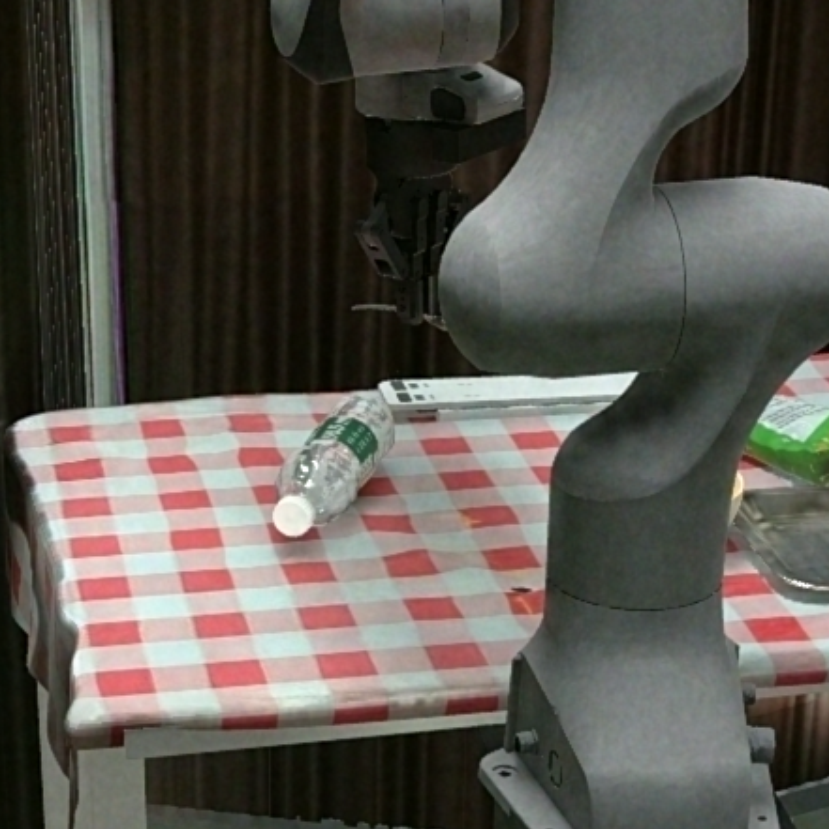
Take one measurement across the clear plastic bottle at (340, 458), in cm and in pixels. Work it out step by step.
Physical size ≈ 5.9 cm
Edge pixels: (308, 436), (368, 478)
Size in the image = sqrt((368 - 308)^2 + (478 - 436)^2) = 73 px
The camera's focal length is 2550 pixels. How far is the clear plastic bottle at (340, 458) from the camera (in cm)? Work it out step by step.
Distance = focal length * physical size / size in the image = 2550 * 5.9 / 73 = 206.1 cm
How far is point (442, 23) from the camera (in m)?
1.848
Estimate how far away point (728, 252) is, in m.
1.465
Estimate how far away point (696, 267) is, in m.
1.462
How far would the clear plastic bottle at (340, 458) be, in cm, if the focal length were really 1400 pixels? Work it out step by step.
Distance = focal length * physical size / size in the image = 1400 * 5.9 / 73 = 113.2 cm
